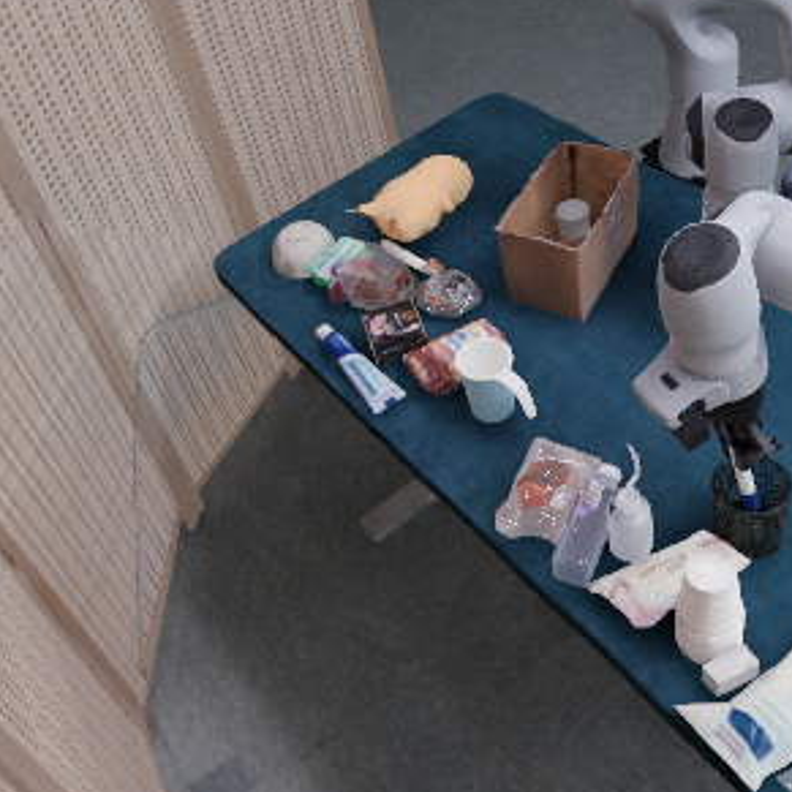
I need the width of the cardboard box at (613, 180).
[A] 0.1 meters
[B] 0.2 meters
B
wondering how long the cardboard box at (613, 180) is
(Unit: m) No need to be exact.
0.3 meters
